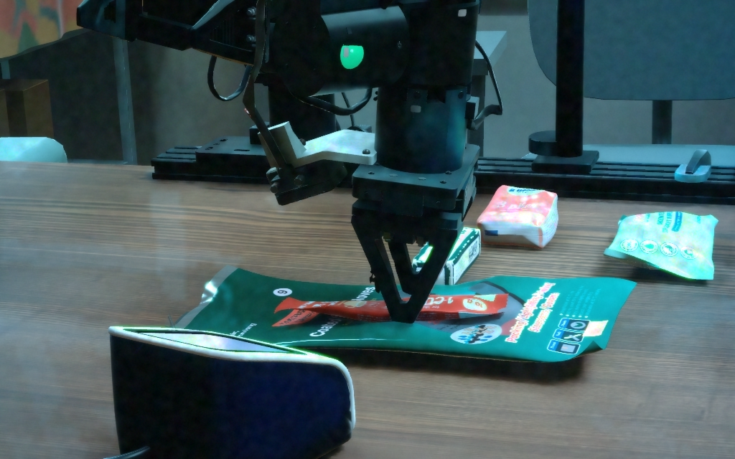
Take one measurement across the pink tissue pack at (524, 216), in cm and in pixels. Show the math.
Real span ≈ 6.3 cm
Edges: (481, 213), (558, 220)
Span in the image = √((558 − 481)² + (220 − 213)²) = 77 px
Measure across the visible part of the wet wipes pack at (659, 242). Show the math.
Real span ≈ 7.2 cm
Edges: (615, 237), (712, 248)
Span in the image = √((712 − 615)² + (248 − 237)²) = 98 px
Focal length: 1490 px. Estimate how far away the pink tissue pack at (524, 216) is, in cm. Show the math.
Depth = focal length × real span ÷ span in the image = 1490 × 6.3 ÷ 77 = 121.9 cm
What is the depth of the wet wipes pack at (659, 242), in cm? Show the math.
Depth = focal length × real span ÷ span in the image = 1490 × 7.2 ÷ 98 = 109.5 cm
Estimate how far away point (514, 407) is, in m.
0.878
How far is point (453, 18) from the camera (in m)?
0.892
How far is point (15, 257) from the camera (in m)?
1.209
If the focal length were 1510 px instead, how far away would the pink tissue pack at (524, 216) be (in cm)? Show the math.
Depth = focal length × real span ÷ span in the image = 1510 × 6.3 ÷ 77 = 123.5 cm
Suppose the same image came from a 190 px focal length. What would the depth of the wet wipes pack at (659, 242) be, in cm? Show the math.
Depth = focal length × real span ÷ span in the image = 190 × 7.2 ÷ 98 = 14.0 cm
